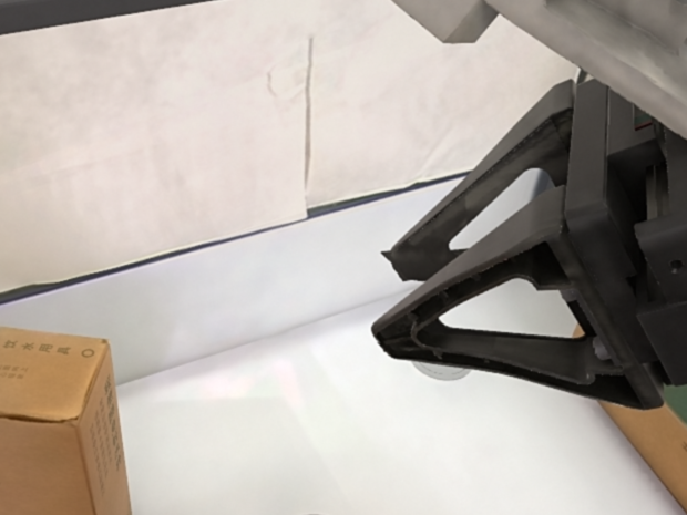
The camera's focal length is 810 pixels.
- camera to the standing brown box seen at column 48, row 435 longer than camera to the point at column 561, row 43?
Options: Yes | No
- Yes
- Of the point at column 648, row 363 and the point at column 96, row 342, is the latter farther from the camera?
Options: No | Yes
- Yes
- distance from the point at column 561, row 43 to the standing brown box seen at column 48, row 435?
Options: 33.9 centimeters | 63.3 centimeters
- 33.9 centimeters
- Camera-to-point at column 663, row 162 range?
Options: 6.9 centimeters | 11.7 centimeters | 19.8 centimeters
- 19.8 centimeters
